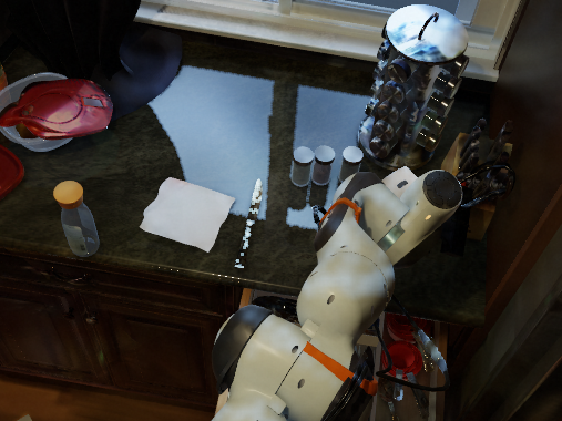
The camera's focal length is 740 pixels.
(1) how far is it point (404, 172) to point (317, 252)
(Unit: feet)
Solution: ~1ft
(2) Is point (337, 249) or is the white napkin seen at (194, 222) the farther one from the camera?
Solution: The white napkin seen at (194, 222), it's more distant.
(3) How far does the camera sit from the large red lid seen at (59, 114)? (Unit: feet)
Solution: That's 5ft.
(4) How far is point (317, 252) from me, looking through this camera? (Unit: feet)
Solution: I'd estimate 4ft.
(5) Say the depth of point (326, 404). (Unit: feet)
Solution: Its depth is about 3ft.
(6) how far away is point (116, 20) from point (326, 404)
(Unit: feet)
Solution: The distance is about 4ft.
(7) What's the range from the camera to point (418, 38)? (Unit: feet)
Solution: 5ft or so.
